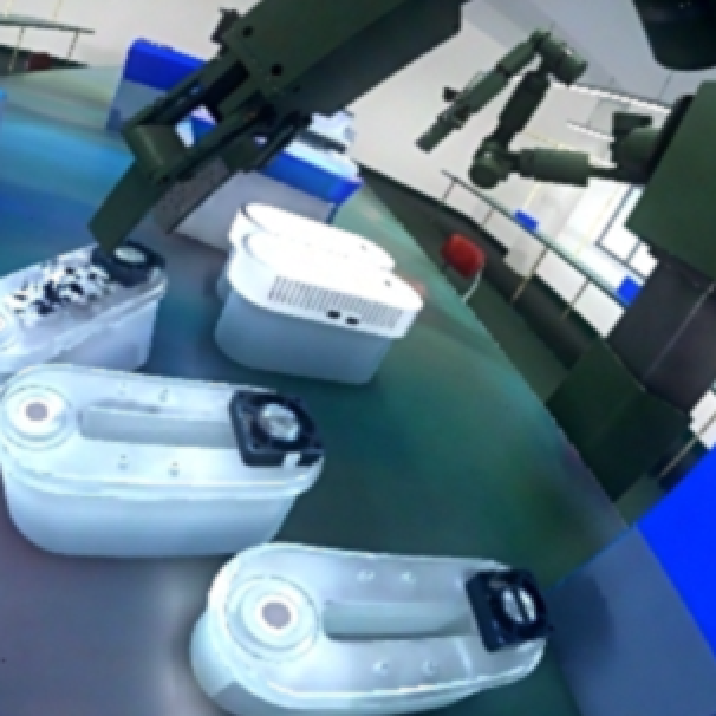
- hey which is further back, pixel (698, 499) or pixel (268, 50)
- Pixel (698, 499) lies farther out.
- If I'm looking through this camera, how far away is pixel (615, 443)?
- Roughly 473 mm from the viewpoint.
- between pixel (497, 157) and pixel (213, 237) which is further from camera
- Pixel (497, 157) is more distant.
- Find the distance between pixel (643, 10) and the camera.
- I'd say 140 mm.
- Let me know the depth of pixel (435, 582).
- Roughly 172 mm.
